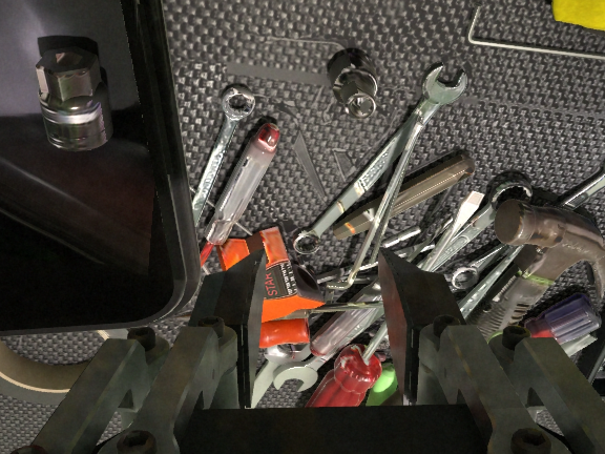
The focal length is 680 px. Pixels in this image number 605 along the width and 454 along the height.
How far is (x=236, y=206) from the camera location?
0.367 meters

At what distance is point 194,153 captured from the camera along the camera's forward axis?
0.361 metres

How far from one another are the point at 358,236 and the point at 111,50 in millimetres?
177

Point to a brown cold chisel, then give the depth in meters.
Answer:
[465,164], 0.366 meters

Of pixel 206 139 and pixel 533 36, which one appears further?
pixel 206 139

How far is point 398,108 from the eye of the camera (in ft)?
1.155

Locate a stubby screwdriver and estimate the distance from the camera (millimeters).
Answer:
(563, 328), 448 millimeters

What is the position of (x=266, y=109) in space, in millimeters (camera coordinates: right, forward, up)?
(-18, 346, 59)

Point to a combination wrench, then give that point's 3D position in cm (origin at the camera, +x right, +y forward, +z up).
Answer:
(430, 91), at (6.4, 34.1, 6.7)

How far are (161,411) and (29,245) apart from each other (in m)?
0.208

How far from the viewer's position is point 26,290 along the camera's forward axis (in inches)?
10.53

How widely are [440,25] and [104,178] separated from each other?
6.79 inches

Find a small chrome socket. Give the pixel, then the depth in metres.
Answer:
[352,75], 0.317 metres

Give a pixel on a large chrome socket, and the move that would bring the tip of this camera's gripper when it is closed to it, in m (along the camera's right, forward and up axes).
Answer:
(70, 78), offset (-0.105, 0.092, 0.073)

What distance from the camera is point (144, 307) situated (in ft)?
0.851

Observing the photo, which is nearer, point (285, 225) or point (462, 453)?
point (462, 453)

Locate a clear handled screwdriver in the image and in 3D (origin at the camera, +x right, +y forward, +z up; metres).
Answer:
(229,202), at (-0.039, 0.367, 0.013)

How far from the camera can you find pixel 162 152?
209 mm

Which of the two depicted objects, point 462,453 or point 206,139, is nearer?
point 462,453

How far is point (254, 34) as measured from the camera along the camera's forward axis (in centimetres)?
31.9

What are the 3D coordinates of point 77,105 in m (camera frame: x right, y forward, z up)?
(-0.098, 0.299, 0.053)

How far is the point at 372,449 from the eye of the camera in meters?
0.100
